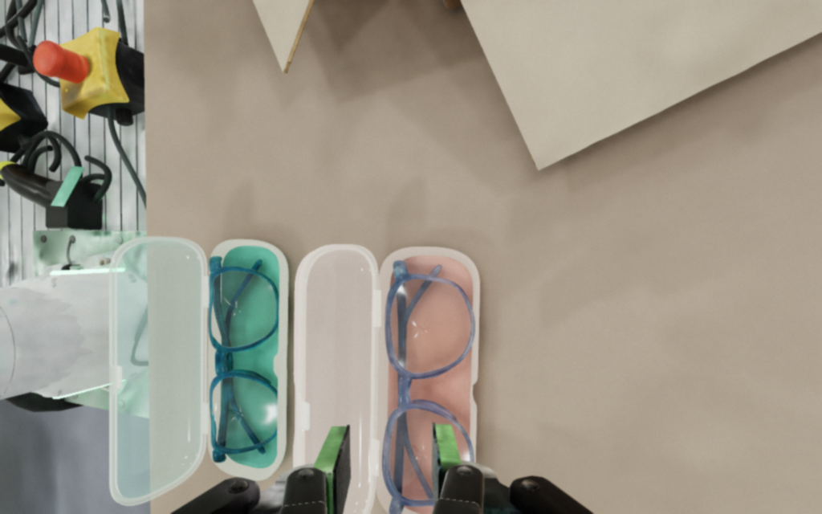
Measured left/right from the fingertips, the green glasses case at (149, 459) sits 167 millimeters left.
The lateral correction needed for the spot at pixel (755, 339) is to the right.
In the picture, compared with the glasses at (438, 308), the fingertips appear lower.
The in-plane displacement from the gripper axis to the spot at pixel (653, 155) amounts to 132 millimeters right and 133 millimeters up.
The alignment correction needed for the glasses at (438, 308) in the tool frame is 24 millimeters right and 51 millimeters up.
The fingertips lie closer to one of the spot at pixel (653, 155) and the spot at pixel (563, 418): the spot at pixel (563, 418).
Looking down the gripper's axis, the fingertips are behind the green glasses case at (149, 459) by 104 millimeters.
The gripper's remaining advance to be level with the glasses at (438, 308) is 63 millimeters.
